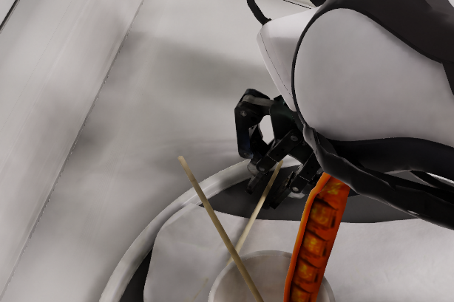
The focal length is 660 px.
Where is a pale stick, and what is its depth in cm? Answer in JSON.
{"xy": [211, 214], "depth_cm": 45.8}
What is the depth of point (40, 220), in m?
0.699
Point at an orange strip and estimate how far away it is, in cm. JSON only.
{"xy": [317, 224], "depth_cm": 43.5}
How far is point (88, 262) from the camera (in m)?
0.661
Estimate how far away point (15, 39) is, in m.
0.698
